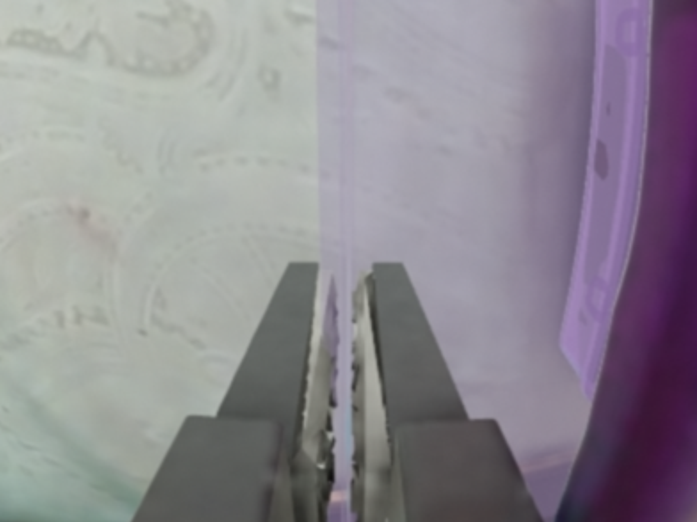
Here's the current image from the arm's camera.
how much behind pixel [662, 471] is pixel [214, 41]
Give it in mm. 49 millimeters.
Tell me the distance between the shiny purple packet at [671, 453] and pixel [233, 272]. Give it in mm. 123 millimeters.
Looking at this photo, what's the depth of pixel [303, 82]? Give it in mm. 126 millimeters.
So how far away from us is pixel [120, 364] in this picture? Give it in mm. 152 millimeters.
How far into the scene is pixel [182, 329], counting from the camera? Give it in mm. 150 millimeters.
